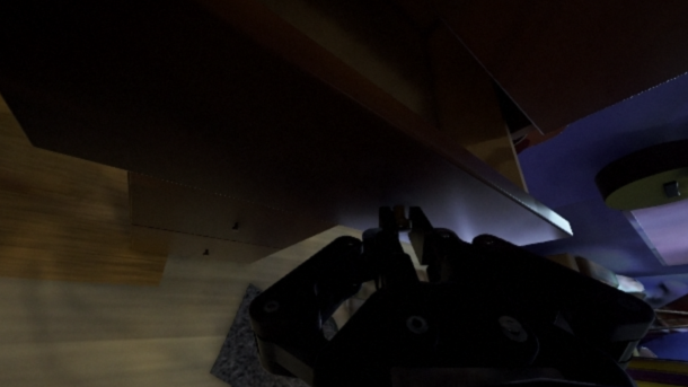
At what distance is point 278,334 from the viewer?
78 mm

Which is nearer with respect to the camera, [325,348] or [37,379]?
[325,348]

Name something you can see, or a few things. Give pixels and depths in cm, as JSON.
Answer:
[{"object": "guitar", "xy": [642, 169], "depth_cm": 80.6}]

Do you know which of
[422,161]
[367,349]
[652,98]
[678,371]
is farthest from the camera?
[652,98]

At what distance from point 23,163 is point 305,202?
1022 millimetres

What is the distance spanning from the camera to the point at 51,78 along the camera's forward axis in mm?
83

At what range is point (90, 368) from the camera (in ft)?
2.125

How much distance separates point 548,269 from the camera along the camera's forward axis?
0.095 metres

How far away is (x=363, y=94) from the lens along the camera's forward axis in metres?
0.091

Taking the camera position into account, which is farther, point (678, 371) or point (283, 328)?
point (678, 371)

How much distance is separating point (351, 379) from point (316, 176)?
94 mm

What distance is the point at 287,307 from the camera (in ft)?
0.266

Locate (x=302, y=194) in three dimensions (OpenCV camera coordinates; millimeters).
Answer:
(-25, 1, 155)

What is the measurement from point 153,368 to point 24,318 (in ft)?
1.047

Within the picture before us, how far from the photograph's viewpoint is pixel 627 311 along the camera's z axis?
0.074 metres

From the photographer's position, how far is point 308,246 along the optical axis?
115.6 cm

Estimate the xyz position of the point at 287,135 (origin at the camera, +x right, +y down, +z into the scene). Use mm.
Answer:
(-23, -23, 105)

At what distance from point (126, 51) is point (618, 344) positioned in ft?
0.555
